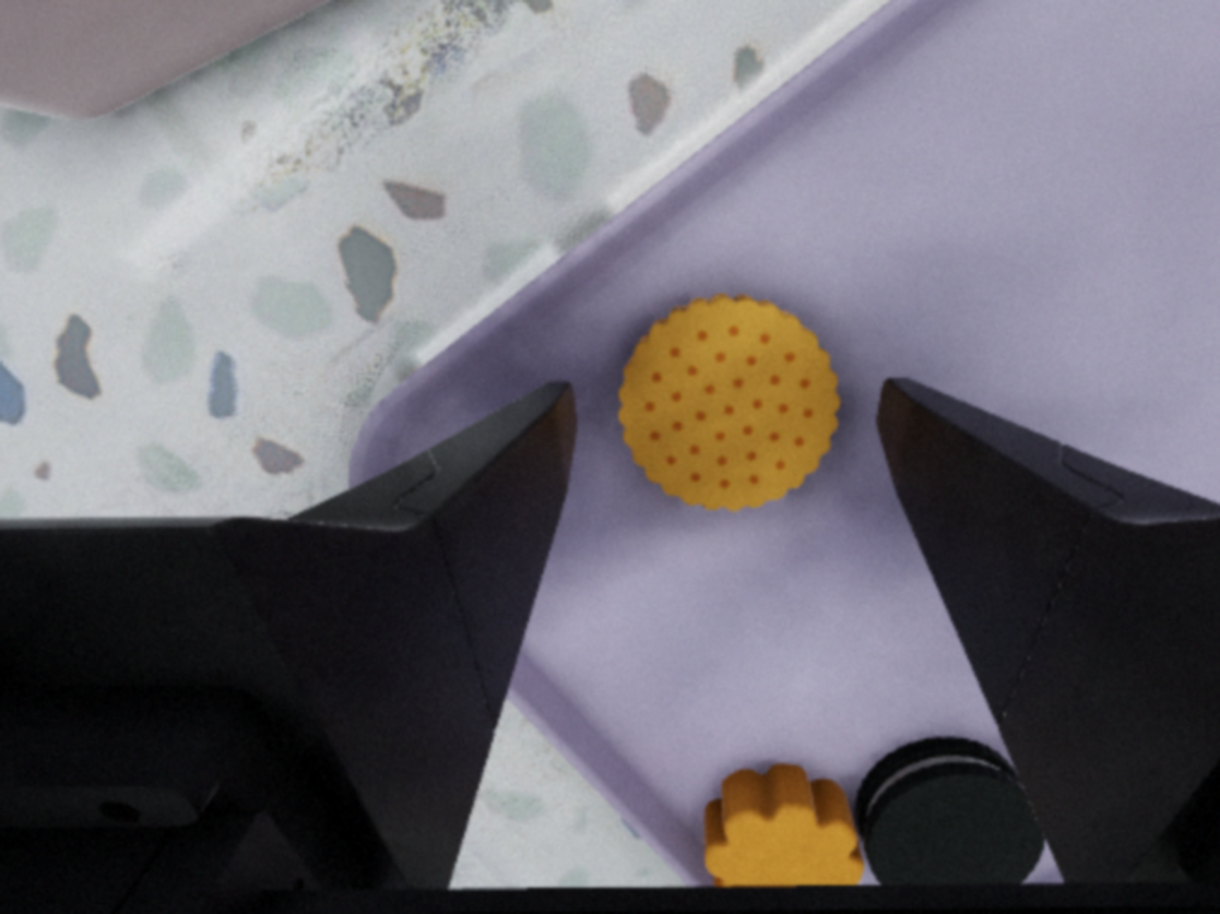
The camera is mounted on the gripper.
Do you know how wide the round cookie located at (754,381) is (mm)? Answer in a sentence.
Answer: The round cookie located at (754,381) has a width of 45 millimeters.
